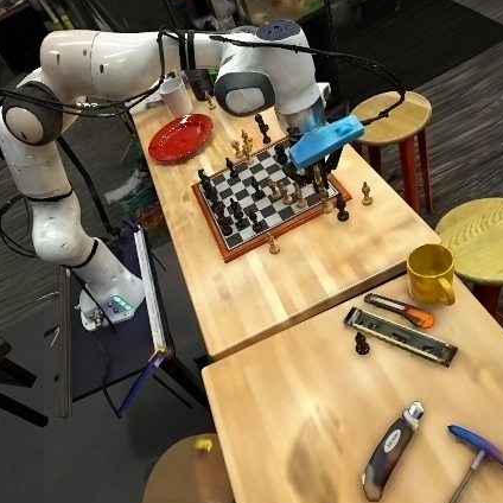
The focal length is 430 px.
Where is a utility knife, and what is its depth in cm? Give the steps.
Location: (370, 476)
Edge pixels: (366, 495), (417, 401)
Size in the image = √((417 - 366)² + (495 - 401)²) = 107 px
Physical size ≈ 19.2 cm
Distance = focal length · physical size / size in the image = 430 · 19.2 / 107 = 77.2 cm
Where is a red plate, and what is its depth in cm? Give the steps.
Location: (180, 132)
Edge pixels: (149, 153), (212, 121)
Size in the image = √((212 - 149)² + (153 - 121)²) = 71 px
Physical size ≈ 25.4 cm
Distance = focal length · physical size / size in the image = 430 · 25.4 / 71 = 153.8 cm
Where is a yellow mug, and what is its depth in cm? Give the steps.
Location: (431, 260)
Edge pixels: (430, 243), (431, 304)
Size in the image = √((431 - 430)² + (304 - 243)²) = 61 px
Physical size ≈ 12.5 cm
Distance = focal length · physical size / size in the image = 430 · 12.5 / 61 = 88.1 cm
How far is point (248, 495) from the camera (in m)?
0.807
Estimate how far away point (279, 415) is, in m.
0.874
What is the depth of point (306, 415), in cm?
85.6
